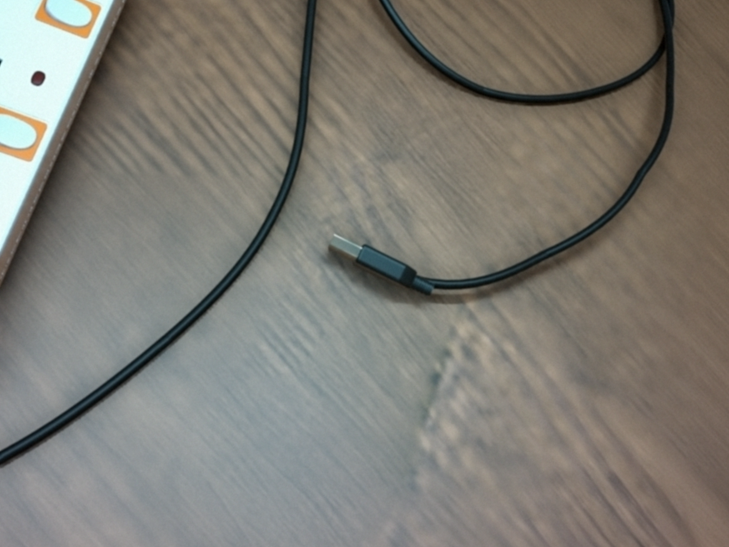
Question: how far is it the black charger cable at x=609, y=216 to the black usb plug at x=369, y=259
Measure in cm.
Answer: approx. 11.0 centimetres

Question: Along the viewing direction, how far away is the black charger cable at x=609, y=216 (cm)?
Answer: approx. 36.8 centimetres

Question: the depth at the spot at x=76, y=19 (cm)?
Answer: approx. 31.1 centimetres

